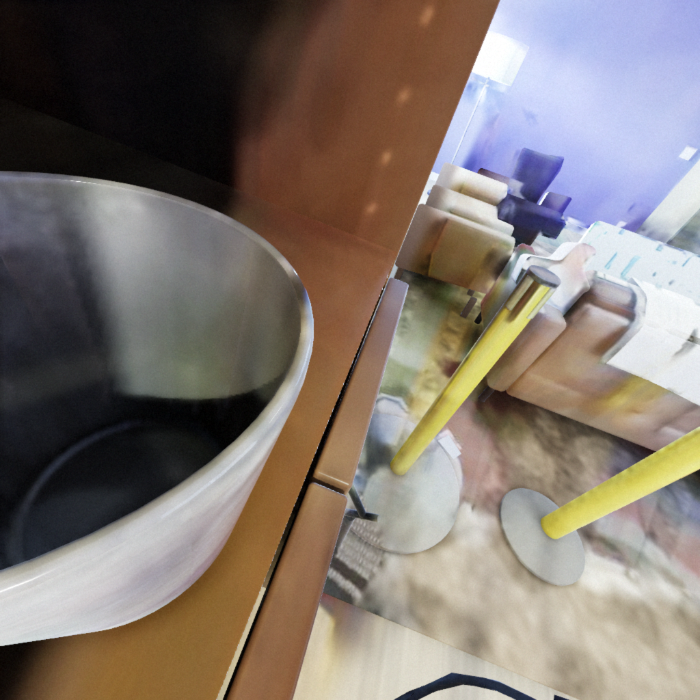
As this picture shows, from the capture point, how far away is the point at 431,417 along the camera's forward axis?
102.5cm

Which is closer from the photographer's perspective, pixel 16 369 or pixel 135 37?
pixel 16 369

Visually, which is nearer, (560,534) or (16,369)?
(16,369)

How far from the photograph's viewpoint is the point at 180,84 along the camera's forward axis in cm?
20.5

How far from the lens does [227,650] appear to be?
2.77 inches

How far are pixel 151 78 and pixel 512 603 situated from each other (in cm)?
153.0

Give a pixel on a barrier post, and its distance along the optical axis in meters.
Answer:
[523,515], 1.301 meters

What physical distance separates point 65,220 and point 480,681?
266 mm

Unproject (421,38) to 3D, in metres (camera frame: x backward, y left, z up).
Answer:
(-0.162, -0.035, 0.154)

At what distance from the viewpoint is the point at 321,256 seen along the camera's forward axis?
0.200 meters

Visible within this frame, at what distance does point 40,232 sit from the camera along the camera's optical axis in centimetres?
6.1

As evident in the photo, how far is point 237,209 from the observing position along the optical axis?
215 mm

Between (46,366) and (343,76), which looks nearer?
(46,366)

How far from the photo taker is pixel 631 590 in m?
1.251

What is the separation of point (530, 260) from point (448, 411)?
847 mm

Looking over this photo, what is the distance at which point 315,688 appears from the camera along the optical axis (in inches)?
33.68

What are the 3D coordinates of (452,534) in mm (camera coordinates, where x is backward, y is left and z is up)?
(-1227, -382, -689)

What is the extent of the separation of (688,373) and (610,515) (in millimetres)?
691
